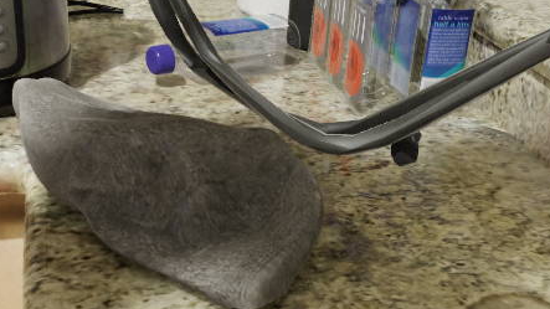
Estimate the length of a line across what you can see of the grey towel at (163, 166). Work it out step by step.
Real span ≈ 10.9 cm
Edge pixels: (118, 254), (190, 115)
Span in pixels = √((190 − 118)² + (254 − 115)²) = 157 px
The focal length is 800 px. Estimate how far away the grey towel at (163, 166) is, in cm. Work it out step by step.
Depth = focal length × real span / span in pixels = 800 × 10.9 / 157 = 55.5 cm
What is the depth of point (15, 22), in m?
0.701
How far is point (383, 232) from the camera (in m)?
0.623
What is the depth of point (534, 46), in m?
0.182
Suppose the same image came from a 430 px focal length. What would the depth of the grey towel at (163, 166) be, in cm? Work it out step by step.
Depth = focal length × real span / span in pixels = 430 × 10.9 / 157 = 29.9 cm
